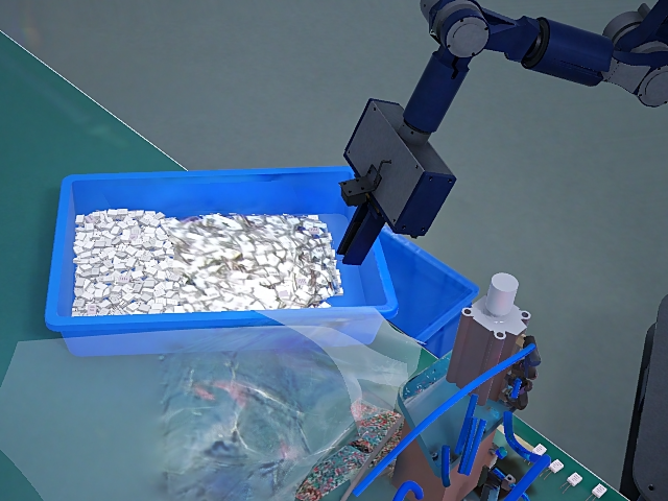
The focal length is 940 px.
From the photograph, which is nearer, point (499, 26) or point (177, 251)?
point (499, 26)

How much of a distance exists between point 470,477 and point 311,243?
17.80 inches

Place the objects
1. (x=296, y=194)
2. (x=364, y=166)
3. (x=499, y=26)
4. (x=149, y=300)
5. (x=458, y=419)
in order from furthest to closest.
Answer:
(x=296, y=194) > (x=149, y=300) > (x=364, y=166) > (x=499, y=26) > (x=458, y=419)

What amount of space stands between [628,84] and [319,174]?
460 millimetres

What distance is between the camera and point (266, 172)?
53.31 inches

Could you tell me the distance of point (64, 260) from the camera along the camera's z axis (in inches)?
47.10

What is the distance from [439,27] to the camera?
101.1cm

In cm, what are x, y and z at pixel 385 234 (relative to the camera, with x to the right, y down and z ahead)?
(10.1, -3.2, 183.0)

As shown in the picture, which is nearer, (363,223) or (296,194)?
(363,223)

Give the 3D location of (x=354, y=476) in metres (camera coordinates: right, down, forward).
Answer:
(0.023, 0.253, 1.053)

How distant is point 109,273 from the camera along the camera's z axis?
126.9cm

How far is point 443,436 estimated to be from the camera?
91.1 cm

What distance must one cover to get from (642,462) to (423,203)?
2.554ft

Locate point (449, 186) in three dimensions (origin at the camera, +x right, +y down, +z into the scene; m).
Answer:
(0.127, -0.071, 1.034)

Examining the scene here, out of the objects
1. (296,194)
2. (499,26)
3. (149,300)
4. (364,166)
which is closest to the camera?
(499,26)

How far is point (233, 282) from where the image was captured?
49.44 inches

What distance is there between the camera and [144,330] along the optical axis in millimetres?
1145

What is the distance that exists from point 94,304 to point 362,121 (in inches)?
16.59

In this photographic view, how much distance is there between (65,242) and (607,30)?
744mm

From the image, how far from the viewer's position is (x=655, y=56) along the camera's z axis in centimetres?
111.2

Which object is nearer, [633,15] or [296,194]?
[633,15]

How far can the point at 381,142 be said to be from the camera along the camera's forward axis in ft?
3.56

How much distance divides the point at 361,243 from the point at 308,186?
0.874 feet
